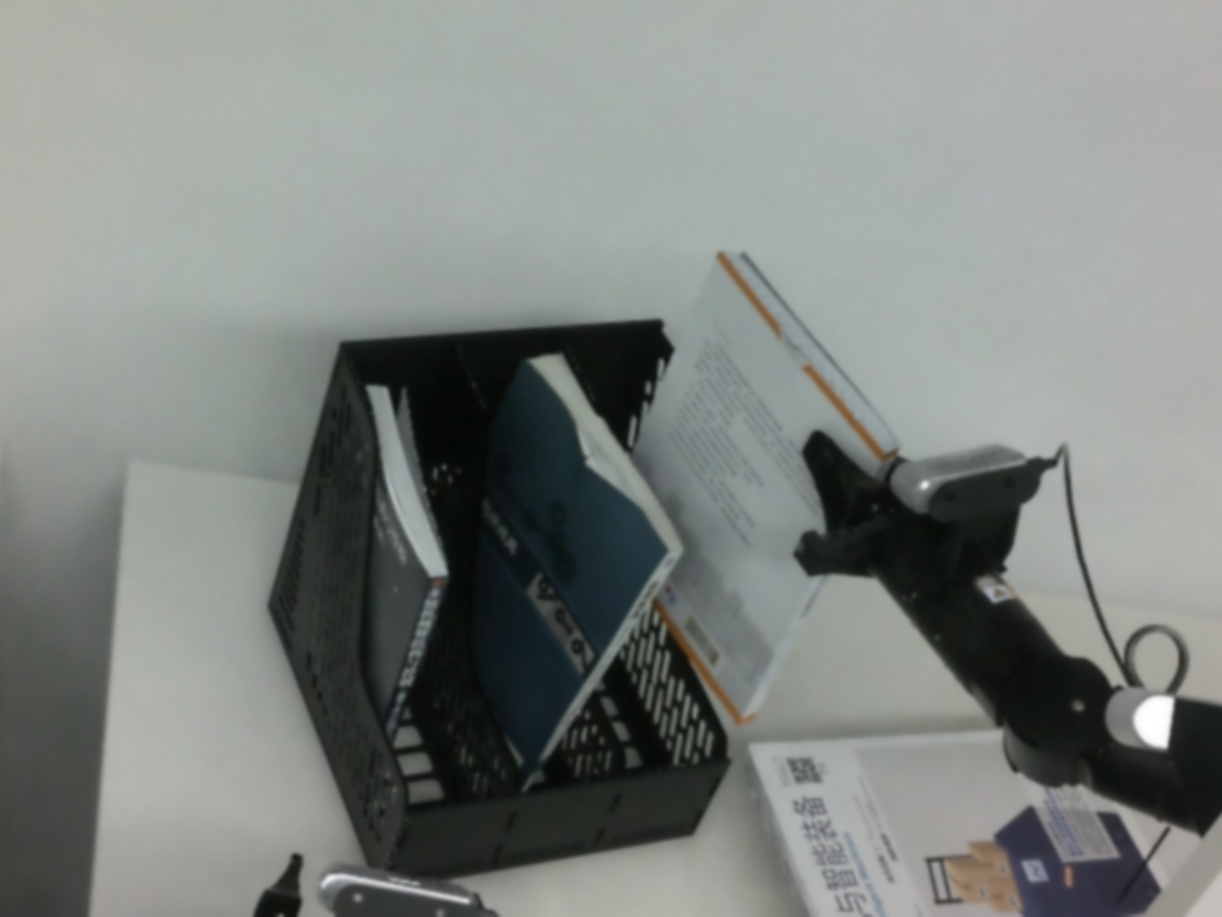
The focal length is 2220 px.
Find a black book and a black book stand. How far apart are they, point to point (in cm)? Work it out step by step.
Black book: at (410, 561), depth ≈ 139.7 cm
Black book stand: at (566, 808), depth ≈ 149.8 cm
Difference in the image plane ≈ 20.3 cm
Depth difference = 149.8 - 139.7 = 10.1 cm
Total distance = √(difference in the image plane² + depth difference²) = √(20.3² + 10.1²) = 22.7 cm
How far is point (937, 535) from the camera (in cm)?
127.3
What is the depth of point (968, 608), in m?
1.25
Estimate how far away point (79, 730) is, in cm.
195.7
